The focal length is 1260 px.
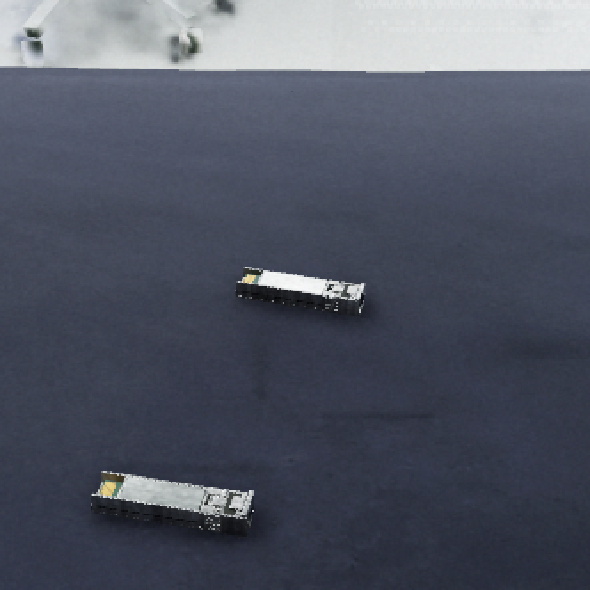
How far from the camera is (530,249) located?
0.618 m

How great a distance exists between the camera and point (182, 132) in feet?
2.354

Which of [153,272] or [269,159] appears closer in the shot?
[153,272]

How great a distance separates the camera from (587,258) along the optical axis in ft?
2.011

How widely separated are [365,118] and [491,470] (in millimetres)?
316

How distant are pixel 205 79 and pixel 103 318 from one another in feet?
0.901

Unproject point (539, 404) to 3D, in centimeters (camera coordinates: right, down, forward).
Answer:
(9.8, 4.4, 51.3)

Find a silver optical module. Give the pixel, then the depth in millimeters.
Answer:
[144,507], 441 millimeters

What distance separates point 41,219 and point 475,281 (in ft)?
0.706

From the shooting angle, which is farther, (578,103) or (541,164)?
(578,103)

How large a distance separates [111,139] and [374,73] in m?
0.187

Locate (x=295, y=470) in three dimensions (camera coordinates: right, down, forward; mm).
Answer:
(0, 65, 472)

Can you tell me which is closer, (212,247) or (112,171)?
(212,247)

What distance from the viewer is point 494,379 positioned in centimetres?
52.6

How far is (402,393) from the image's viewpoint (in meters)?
0.515

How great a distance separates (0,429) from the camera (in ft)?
1.591

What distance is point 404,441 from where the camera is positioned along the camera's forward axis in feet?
1.605

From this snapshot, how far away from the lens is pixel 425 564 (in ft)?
1.422
